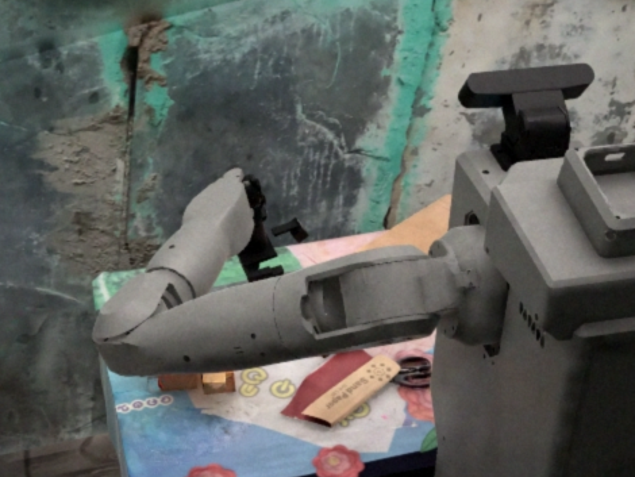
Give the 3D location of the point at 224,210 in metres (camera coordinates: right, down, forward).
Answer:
(-0.155, -0.047, 1.797)

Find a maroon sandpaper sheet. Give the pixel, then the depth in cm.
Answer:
(322, 397), 191.9 cm

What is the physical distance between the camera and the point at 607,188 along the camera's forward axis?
1.20m

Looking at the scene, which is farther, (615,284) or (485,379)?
(485,379)

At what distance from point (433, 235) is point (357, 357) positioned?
1.447 feet

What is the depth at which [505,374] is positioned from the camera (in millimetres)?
1356

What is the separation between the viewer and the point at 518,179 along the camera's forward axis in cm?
123.0

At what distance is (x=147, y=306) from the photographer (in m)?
1.56

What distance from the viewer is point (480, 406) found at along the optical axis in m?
1.46

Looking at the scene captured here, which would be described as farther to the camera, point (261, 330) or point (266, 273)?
point (266, 273)

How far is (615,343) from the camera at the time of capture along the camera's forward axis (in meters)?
1.17

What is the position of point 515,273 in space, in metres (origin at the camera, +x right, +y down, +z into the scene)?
(0.215, 0.038, 1.180)

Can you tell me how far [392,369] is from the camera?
78.31 inches

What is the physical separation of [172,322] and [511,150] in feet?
1.67

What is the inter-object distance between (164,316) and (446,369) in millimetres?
421

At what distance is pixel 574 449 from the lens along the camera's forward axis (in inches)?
49.22

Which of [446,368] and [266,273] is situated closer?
[446,368]

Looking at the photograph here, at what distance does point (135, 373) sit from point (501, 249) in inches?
23.61

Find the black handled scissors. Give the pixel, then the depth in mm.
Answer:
(397, 380), 1991 mm
